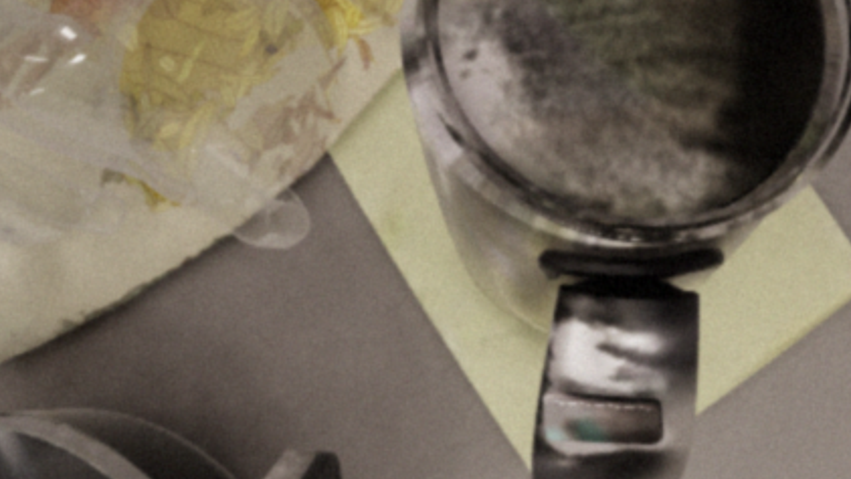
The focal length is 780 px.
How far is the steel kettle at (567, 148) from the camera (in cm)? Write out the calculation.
Physical size ≈ 9.5 cm
Edge pixels: (402, 69), (749, 235)
Apparent size = √((749 - 402)² + (235 - 69)²) = 385 px
Depth = focal length × physical size / apparent size = 780 × 9.5 / 385 = 19.2 cm
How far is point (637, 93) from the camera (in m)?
0.18
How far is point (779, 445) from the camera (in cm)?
38.5
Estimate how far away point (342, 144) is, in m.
0.42
